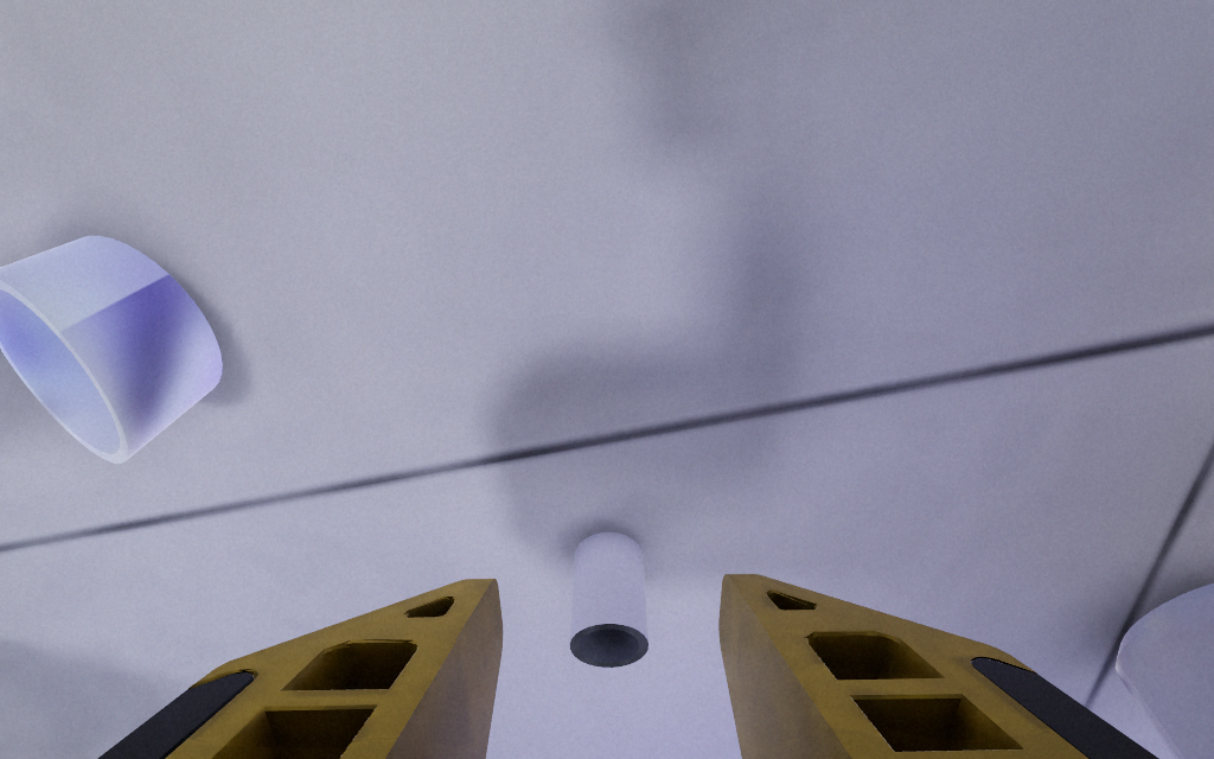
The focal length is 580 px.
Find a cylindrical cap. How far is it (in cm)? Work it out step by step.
Location: (614, 595)
Edges: (572, 600), (646, 600)
Size in the image = 646 − 572 = 74 px
Actual size ≈ 1.6 cm
Depth = focal length × actual size ÷ size in the image = 580 × 1.6 ÷ 74 = 12.5 cm
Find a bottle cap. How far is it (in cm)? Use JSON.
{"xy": [146, 335], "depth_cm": 9.2}
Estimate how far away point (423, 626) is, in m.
0.073
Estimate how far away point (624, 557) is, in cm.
12.8
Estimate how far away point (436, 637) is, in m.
0.070
